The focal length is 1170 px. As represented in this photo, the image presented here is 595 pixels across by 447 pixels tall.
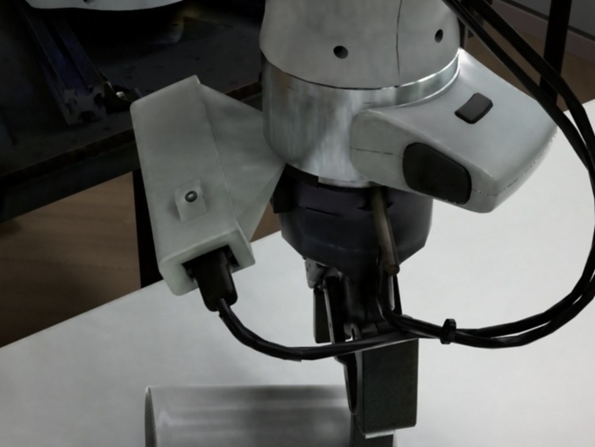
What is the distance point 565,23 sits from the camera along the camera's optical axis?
4.303 ft

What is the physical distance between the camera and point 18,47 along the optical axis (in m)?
0.99

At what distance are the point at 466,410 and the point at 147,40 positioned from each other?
454mm

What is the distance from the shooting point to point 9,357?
759 millimetres

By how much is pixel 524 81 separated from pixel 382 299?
0.362ft

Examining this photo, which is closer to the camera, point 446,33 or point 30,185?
point 446,33

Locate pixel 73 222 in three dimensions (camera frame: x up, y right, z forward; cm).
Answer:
(0.3, -42.3, 221.5)

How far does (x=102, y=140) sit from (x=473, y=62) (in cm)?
40.5

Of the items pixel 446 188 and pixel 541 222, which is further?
pixel 541 222

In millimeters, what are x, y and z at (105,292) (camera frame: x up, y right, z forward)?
(-119, -334, 2032)

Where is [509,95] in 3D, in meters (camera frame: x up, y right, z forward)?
(0.056, 0.093, 0.512)

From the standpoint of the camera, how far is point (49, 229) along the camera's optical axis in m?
2.19

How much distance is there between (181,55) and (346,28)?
0.53 m

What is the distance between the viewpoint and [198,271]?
0.47m

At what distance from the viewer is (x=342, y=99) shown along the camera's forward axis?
483 mm

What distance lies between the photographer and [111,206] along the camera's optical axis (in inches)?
89.04

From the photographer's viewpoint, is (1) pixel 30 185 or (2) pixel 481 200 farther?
(1) pixel 30 185

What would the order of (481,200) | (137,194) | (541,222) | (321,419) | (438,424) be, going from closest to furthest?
(481,200), (321,419), (438,424), (541,222), (137,194)

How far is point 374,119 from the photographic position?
483 millimetres

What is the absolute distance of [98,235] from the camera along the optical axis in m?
2.18

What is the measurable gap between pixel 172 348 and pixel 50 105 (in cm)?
24.5

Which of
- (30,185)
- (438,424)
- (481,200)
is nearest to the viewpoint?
(481,200)

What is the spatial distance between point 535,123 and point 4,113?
0.51 meters
